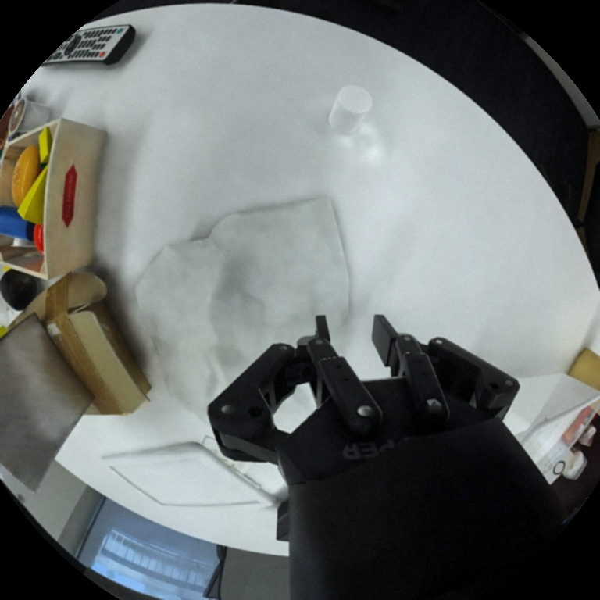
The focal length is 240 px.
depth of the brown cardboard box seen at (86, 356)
It's roughly 6.0 inches from the lens.
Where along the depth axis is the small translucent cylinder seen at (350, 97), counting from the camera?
4.2 inches, roughly.
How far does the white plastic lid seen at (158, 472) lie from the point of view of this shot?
11.3 inches from the camera.
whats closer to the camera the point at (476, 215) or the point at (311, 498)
The point at (311, 498) is closer to the camera.
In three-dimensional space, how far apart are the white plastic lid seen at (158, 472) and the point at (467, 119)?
24.5 inches or so.
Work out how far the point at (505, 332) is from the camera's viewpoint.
I'd estimate 8.2 inches.
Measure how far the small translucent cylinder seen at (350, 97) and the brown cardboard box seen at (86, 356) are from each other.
I get 11.3 inches.
